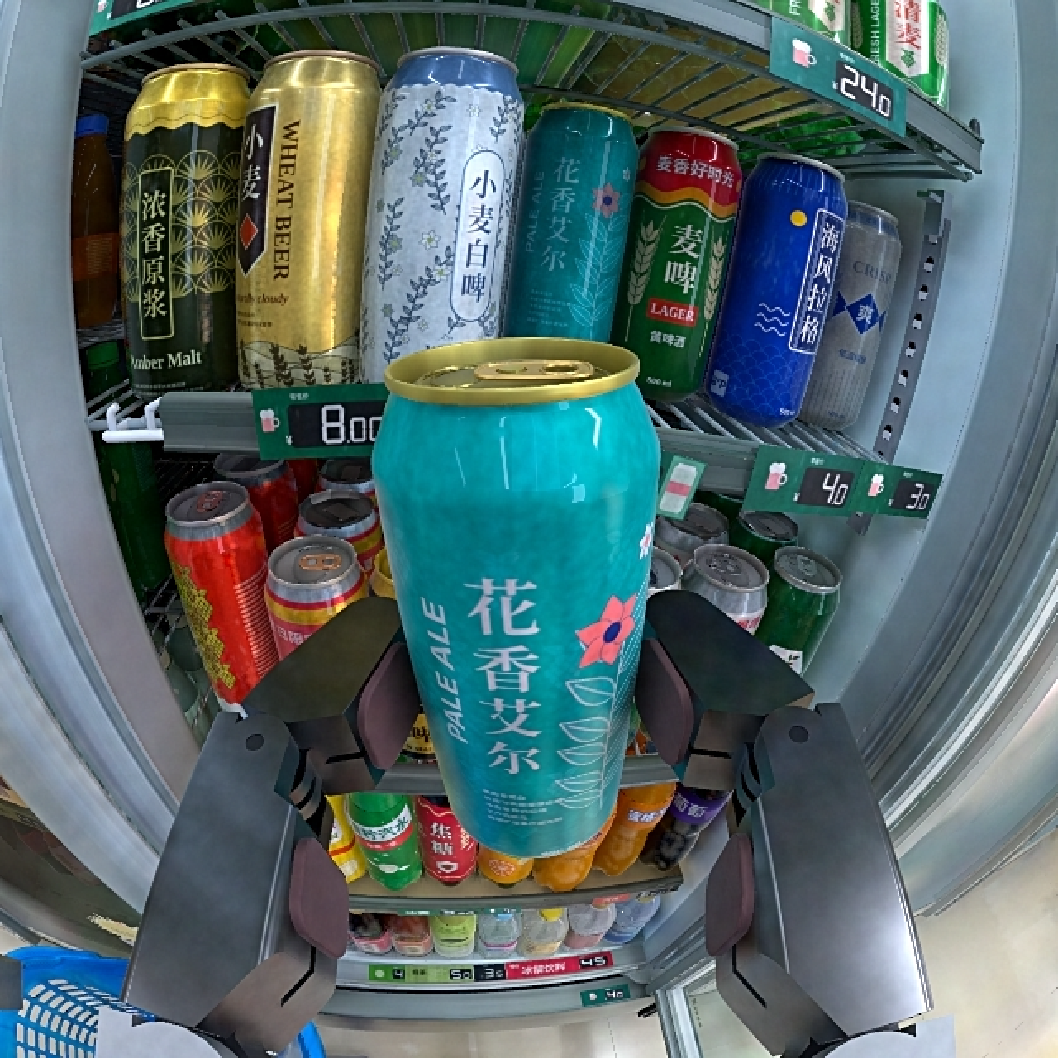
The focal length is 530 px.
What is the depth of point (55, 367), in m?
0.170
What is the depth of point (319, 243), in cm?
18.8
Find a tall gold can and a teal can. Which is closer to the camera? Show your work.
Tall gold can: at (283, 204), depth ≈ 17.2 cm
Teal can: at (513, 590), depth ≈ 9.9 cm
Compare the depths: 9.9 < 17.2
Closer to the camera: teal can
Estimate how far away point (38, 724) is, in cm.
18.6
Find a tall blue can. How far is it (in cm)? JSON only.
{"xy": [748, 374], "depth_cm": 28.0}
